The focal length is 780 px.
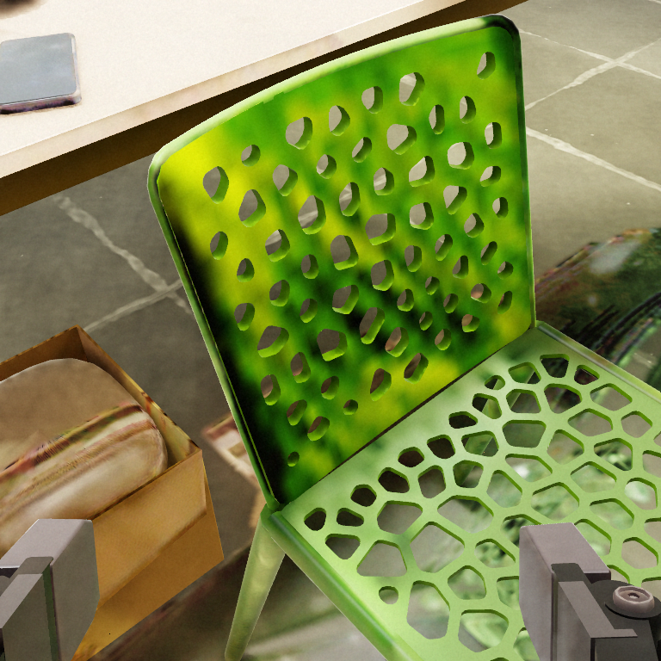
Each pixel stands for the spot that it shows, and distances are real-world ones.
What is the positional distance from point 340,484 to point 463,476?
516 mm

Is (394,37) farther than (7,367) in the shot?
No

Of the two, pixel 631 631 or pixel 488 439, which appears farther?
pixel 488 439

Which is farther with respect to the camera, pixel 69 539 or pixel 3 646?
pixel 69 539

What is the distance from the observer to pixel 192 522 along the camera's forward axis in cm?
100.3

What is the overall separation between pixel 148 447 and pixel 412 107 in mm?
566

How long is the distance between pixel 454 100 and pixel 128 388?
0.643 meters

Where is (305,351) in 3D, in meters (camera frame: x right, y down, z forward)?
(-0.022, 0.018, 0.685)

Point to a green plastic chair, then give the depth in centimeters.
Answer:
[496,35], 69.1 centimeters

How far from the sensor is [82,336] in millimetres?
1182

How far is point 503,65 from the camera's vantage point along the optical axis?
70.9 cm

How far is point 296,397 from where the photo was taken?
69.3 centimetres

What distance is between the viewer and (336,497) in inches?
29.01

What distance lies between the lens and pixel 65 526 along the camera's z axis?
0.124 meters

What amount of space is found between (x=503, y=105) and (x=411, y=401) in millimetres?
305

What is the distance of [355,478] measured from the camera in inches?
29.60

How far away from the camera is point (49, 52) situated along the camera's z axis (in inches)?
28.19

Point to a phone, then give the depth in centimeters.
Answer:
[21,76], 68.0 centimeters

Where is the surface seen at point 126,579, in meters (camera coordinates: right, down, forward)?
(-0.250, 0.305, 0.957)
